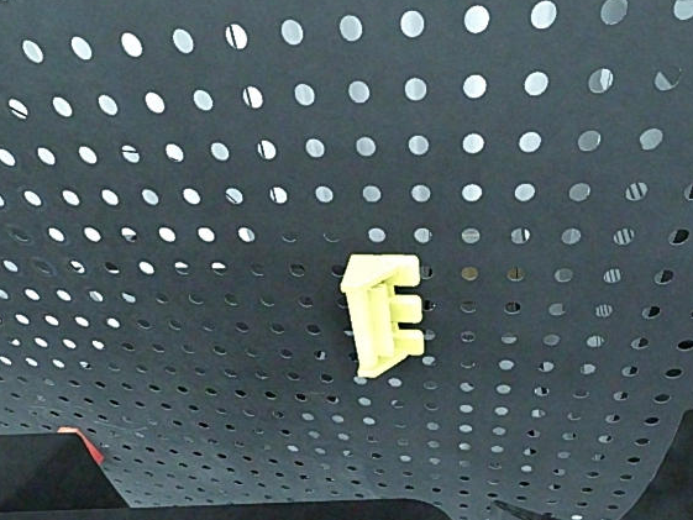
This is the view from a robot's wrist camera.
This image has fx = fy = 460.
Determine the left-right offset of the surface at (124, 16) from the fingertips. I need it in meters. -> Left: 0.075m.
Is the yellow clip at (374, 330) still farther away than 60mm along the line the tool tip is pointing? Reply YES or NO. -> NO.
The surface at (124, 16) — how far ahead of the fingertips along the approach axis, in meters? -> 0.035m.
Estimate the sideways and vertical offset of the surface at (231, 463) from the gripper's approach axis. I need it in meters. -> Left: 0.101m, down: 0.085m.
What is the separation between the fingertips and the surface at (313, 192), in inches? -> 4.3in.
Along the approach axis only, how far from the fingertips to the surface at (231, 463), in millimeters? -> 111mm.
